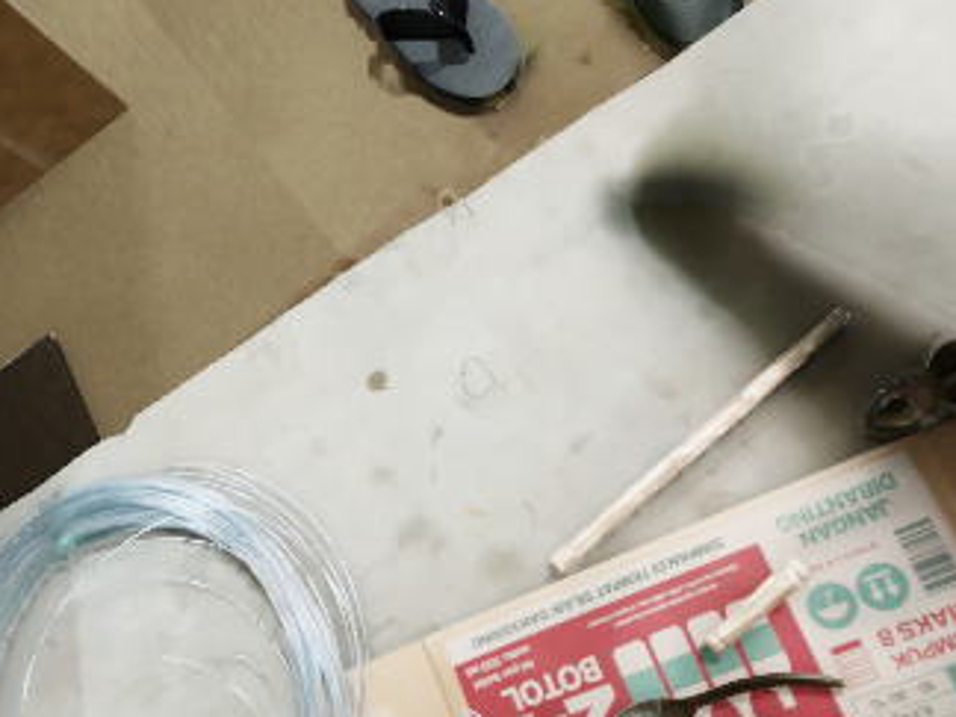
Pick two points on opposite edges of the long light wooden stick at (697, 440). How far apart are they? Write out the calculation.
Real span: about 26.9 cm
Opposite edges: (555, 566), (844, 312)
Span in the image = sqrt((844 - 555)^2 + (566 - 312)^2) = 385 px
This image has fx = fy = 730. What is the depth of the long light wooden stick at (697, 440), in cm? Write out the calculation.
Distance from the camera = focal length * real span / span in the image = 730 * 26.9 / 385 = 51.0 cm
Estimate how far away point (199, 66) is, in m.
0.902
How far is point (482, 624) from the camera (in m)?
0.551
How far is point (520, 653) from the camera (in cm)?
54.1
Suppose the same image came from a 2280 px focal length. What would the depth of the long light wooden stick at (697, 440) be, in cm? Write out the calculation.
Distance from the camera = focal length * real span / span in the image = 2280 * 26.9 / 385 = 159.3 cm
